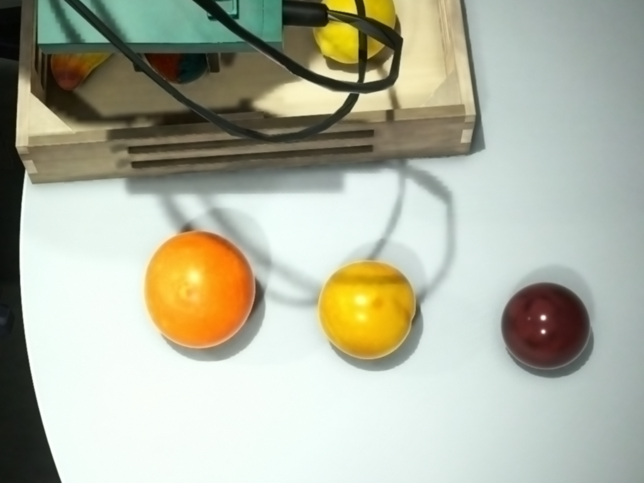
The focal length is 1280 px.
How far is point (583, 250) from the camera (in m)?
0.838
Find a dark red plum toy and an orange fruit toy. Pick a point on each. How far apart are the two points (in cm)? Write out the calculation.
Dark red plum toy: pixel (556, 312), depth ~ 77.1 cm
Orange fruit toy: pixel (190, 283), depth ~ 77.3 cm
Gap in the image plane ~ 22.1 cm
Depth gap = 77.3 - 77.1 = 0.2 cm
Distance = sqrt(gap in the image plane**2 + depth gap**2) = sqrt(22.1**2 + 0.2**2) = 22.1 cm
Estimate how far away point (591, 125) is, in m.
0.879
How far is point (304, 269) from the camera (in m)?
0.845
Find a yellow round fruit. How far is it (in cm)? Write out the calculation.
Pixel: (370, 302)
Opposite edges: (350, 355), (381, 262)
Size in pixels = sqrt((381 - 350)**2 + (355 - 262)**2) = 98 px
Physical size ~ 6.0 cm
Depth = focal length * physical size / size in pixels = 1280 * 6.0 / 98 = 78.4 cm
